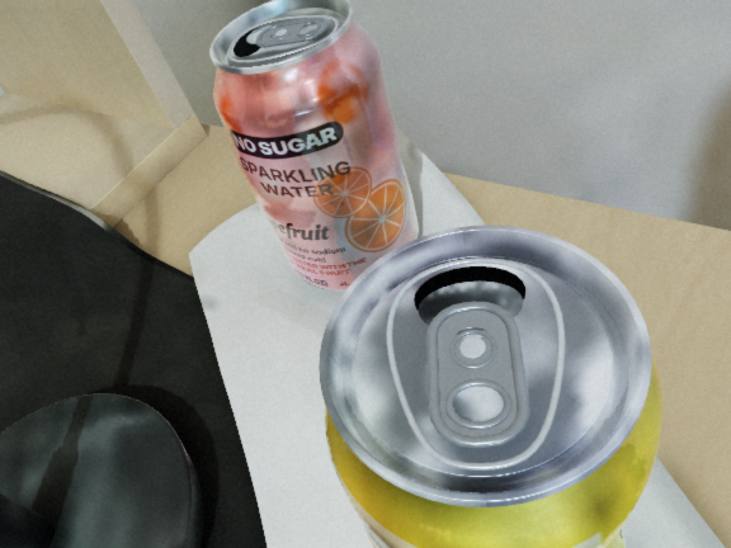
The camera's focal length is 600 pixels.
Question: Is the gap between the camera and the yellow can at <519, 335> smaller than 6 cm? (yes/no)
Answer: No

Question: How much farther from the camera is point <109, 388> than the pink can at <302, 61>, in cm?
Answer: 8.2 cm farther.

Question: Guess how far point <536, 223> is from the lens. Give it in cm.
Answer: Roughly 28.8 cm from the viewpoint.

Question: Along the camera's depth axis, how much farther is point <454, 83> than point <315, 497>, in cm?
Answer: By about 48.8 cm.

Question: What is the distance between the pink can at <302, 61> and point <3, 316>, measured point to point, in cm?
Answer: I'd say 22.7 cm.

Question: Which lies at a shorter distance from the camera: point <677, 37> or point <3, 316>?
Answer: It looks like point <3, 316> is nearer.

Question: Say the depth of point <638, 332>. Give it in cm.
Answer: It's roughly 9.7 cm from the lens.

